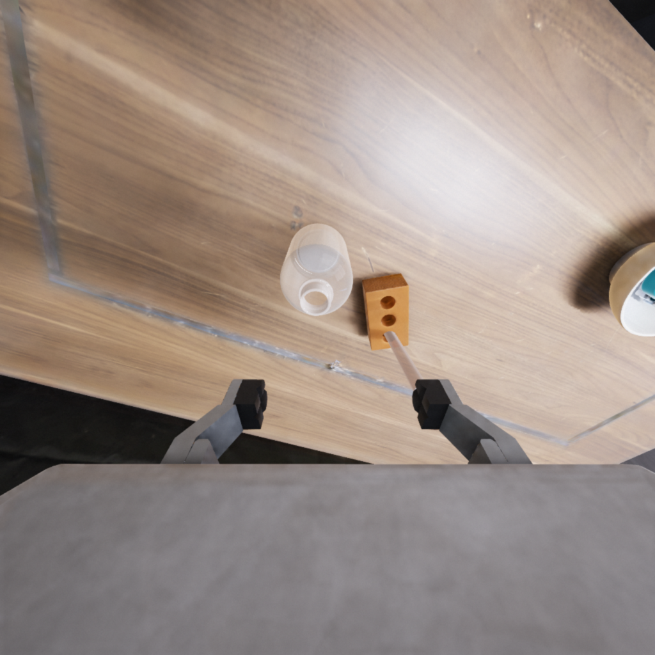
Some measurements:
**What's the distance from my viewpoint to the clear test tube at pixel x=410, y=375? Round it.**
About 11 inches.

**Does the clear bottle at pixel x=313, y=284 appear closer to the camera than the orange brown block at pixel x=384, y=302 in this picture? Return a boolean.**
True

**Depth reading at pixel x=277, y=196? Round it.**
About 11 inches.

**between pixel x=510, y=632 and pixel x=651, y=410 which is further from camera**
Pixel x=651, y=410.

